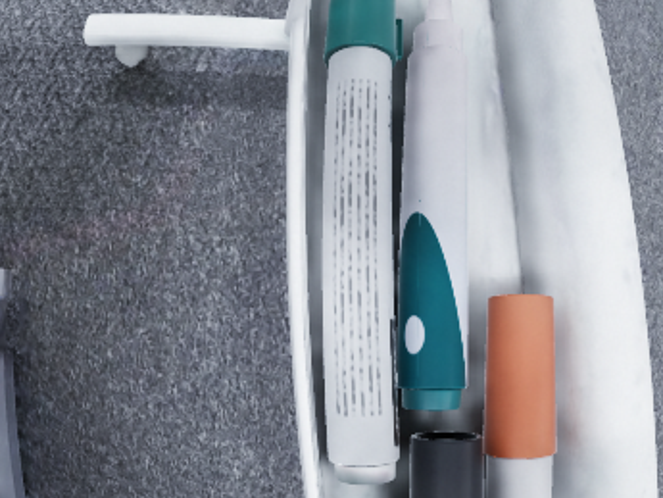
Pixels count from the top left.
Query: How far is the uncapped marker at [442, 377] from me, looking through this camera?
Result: Approximately 12.3 cm
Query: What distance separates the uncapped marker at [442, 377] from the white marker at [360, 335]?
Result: Approximately 2.2 cm
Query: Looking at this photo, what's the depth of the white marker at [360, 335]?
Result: Approximately 12.1 cm
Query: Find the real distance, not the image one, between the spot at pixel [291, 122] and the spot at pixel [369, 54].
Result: Approximately 67.7 cm
